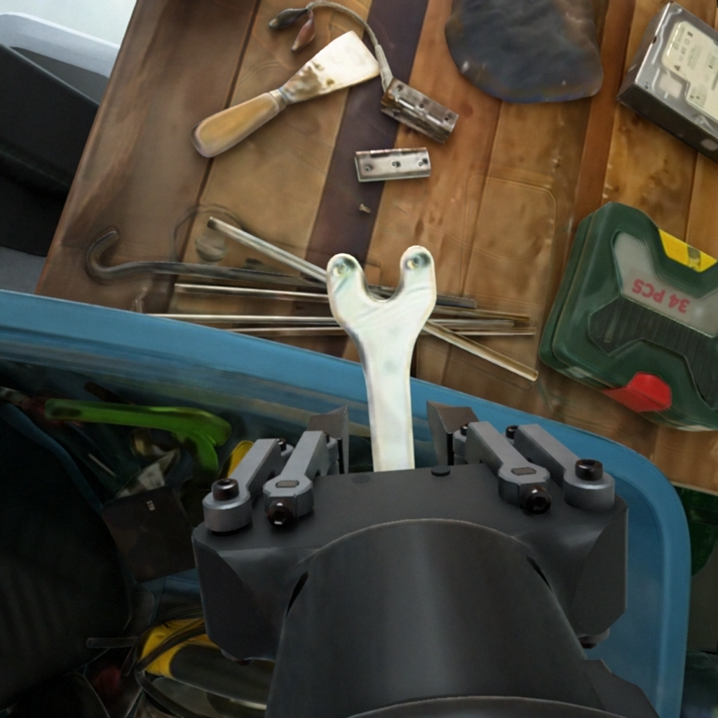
camera to the green tool case at <640, 322> distance pls
I need it in cm. Just the number.
47.3
How far away does the black external hard drive at <146, 529> sit from the point where this was shot (cm)? Just the number.
63.5
Range to the steel rod at <303, 298> (cm)? Just the number.
44.3
